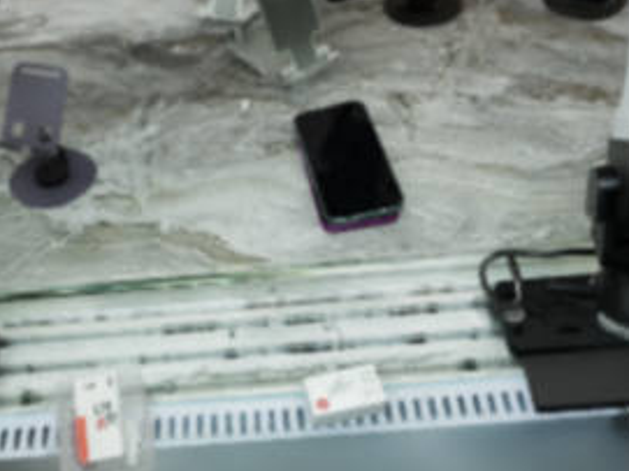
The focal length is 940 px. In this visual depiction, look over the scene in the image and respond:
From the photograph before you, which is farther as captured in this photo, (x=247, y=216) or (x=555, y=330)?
(x=247, y=216)

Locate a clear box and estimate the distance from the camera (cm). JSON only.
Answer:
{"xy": [89, 444], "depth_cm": 66.8}

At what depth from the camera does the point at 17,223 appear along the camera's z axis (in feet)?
2.83

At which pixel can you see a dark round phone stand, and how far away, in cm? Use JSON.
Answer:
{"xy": [35, 177], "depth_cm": 89.4}

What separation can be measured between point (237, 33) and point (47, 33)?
0.765 ft

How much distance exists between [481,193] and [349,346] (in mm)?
205

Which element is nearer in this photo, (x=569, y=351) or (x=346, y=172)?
(x=569, y=351)

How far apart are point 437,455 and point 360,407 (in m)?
0.07

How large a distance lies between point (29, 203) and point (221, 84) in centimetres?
24.5

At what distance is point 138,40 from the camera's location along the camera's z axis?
3.466 feet

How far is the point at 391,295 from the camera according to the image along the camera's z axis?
2.701ft

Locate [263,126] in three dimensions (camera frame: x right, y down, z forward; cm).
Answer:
(-5.2, -10.9, 94.5)

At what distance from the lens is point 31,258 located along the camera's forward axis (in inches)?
32.70

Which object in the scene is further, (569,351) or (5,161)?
(5,161)

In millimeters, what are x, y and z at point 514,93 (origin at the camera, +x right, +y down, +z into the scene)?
(196, -139, 964)

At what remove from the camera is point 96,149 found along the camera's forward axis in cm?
93.1

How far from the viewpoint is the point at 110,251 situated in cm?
83.4

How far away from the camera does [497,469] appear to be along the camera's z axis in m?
0.68

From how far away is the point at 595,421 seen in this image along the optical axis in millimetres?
703
